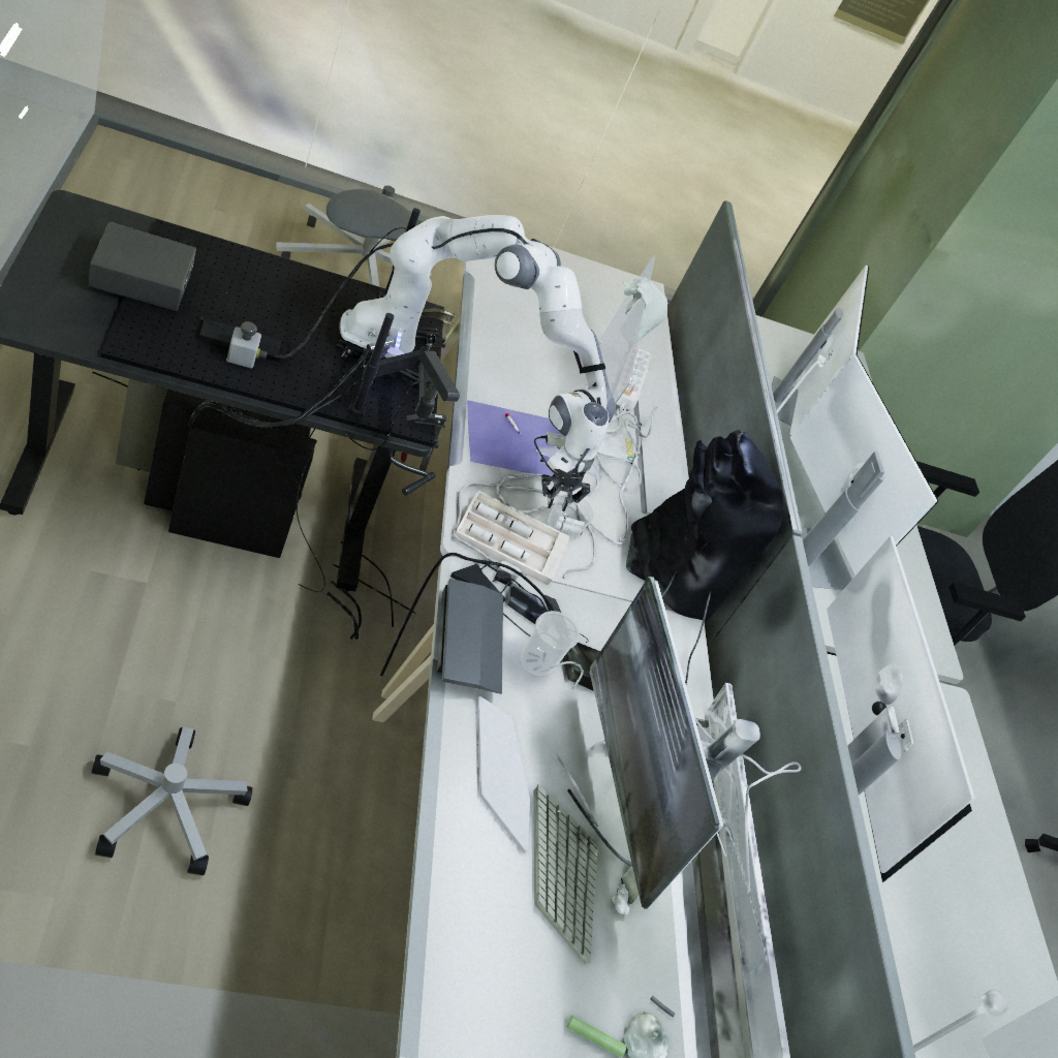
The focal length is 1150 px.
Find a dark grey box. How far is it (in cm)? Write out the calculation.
Pixel: (134, 274)
Edges: (95, 252), (188, 280)
Span in the image = √((188 - 95)² + (280 - 252)²) = 97 px
Physical span ≈ 24.8 cm
Distance = focal length × physical span / span in the image = 1150 × 24.8 / 97 = 294.0 cm
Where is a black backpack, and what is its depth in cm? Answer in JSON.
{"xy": [710, 553], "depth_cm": 298.4}
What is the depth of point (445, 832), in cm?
244.8
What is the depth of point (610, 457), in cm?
348.5
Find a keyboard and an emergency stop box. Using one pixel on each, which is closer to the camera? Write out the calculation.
Keyboard: at (566, 885), depth ≈ 244.2 cm
Emergency stop box: at (241, 353), depth ≈ 307.9 cm
Compare the depths: 244.2 < 307.9
Closer to the camera: keyboard
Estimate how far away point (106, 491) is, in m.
3.635
